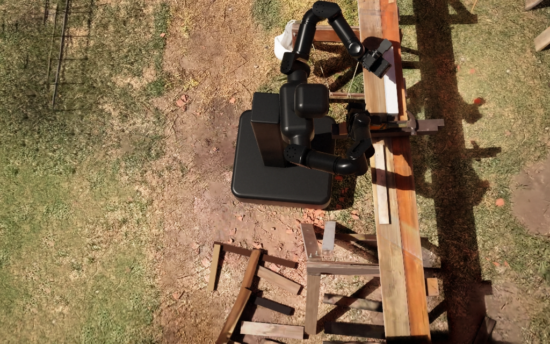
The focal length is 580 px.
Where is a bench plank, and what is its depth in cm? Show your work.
Pixel: (390, 296)
Edges: (377, 241), (401, 239)
Size in pixels = sqrt((401 - 377)^2 + (241 - 239)^2) = 24 px
True size ≈ 12.4 cm
Depth = focal length * true size / size in pixels = 580 * 12.4 / 24 = 299.7 cm
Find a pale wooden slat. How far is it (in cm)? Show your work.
Pixel: (378, 148)
Edges: (378, 143), (384, 224)
Size in pixels = sqrt((384 - 378)^2 + (224 - 143)^2) = 81 px
True size ≈ 43.7 cm
Depth = focal length * true size / size in pixels = 580 * 43.7 / 81 = 312.9 cm
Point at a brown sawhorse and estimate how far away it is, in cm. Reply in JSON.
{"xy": [312, 298], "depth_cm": 320.5}
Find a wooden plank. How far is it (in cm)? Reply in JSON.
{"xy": [544, 37], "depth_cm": 386.4}
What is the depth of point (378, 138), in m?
3.152
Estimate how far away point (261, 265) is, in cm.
368.6
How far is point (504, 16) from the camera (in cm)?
402.7
